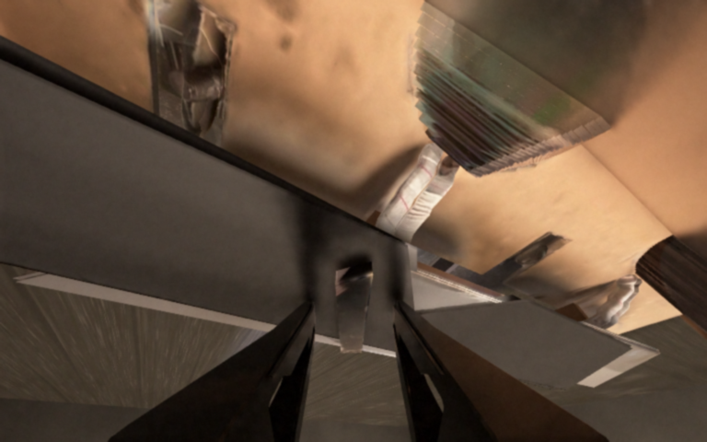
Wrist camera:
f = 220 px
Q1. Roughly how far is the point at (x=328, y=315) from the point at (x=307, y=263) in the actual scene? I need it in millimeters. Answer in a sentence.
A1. The vector from the point at (x=328, y=315) to the point at (x=307, y=263) has a length of 46 mm.

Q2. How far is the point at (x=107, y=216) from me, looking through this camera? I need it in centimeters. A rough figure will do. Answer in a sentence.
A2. The point at (x=107, y=216) appears at a camera distance of 7 cm.

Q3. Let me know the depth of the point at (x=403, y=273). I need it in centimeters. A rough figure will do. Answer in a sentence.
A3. The camera sees the point at (x=403, y=273) at a depth of 10 cm.

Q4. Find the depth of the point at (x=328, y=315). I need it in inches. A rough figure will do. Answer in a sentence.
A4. Seen from the camera, the point at (x=328, y=315) lies at a depth of 5 in.

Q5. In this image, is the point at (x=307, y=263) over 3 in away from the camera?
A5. Yes

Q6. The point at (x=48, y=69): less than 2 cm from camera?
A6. No

